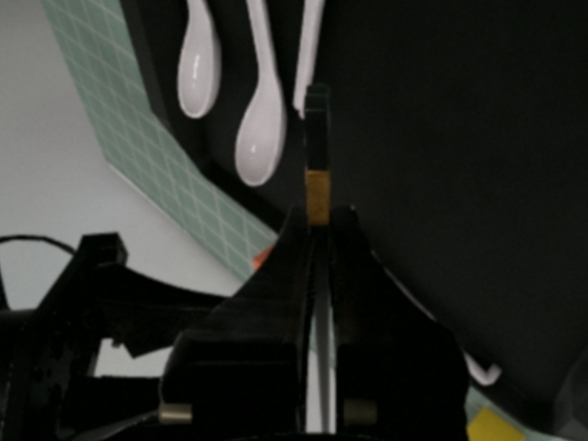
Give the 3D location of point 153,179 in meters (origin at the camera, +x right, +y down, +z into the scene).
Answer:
(-0.182, -0.054, 0.667)

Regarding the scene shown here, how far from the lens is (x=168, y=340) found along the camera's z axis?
252mm

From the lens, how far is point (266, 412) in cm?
9.7

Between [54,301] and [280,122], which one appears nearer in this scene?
[54,301]

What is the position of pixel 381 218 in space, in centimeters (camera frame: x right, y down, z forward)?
(5.9, -0.2, 33.1)

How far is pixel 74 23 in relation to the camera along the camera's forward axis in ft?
1.878

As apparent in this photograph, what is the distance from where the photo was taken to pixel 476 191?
25.5cm

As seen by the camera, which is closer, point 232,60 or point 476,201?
point 476,201

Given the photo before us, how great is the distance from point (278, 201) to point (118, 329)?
0.693ft

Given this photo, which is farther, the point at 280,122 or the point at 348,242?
the point at 280,122

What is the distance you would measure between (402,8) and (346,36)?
0.043 metres

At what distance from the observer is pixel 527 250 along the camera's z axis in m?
0.250

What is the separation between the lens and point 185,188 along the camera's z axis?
1.947 ft

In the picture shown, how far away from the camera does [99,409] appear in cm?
19.6

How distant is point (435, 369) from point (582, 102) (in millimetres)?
151

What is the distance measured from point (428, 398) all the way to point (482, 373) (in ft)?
0.818

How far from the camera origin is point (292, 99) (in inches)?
13.16
